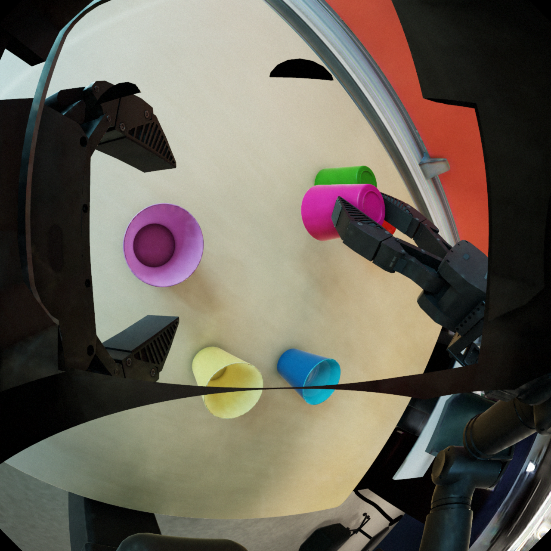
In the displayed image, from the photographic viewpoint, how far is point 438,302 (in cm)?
20.1

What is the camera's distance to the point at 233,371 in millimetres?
341

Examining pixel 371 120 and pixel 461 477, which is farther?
pixel 371 120

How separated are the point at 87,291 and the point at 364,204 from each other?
26.1cm

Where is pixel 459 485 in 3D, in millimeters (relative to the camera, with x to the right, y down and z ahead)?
(300, 342, 241)

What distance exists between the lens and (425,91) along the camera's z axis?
0.058 feet

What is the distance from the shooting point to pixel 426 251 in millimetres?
213

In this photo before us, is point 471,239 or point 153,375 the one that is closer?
point 153,375

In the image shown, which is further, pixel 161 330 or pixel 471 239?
pixel 471 239

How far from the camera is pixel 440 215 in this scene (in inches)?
24.30

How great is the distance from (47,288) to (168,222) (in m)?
0.233

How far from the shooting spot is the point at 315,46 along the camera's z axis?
382 mm

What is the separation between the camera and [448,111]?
0.376m

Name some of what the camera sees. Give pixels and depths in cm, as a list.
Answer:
- purple plastic cup (160, 239): 28.7 cm

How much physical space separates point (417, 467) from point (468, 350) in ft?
4.676

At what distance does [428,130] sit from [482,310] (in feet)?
1.609

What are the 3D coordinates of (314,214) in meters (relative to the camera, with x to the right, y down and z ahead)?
(0.047, -0.073, 0.300)

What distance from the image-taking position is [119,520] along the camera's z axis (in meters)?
0.244
